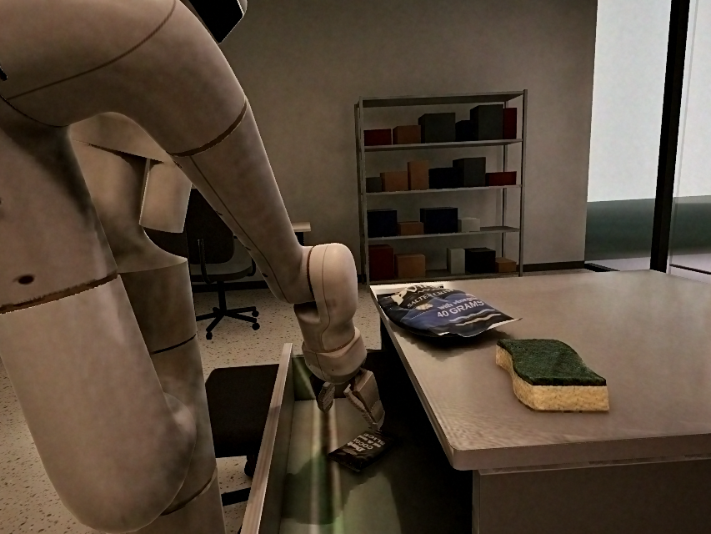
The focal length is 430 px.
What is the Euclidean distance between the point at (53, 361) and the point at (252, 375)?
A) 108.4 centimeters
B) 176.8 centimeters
A
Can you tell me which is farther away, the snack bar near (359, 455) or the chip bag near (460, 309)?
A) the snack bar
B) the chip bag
A
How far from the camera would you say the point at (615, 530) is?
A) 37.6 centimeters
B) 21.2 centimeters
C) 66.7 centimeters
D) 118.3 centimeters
A
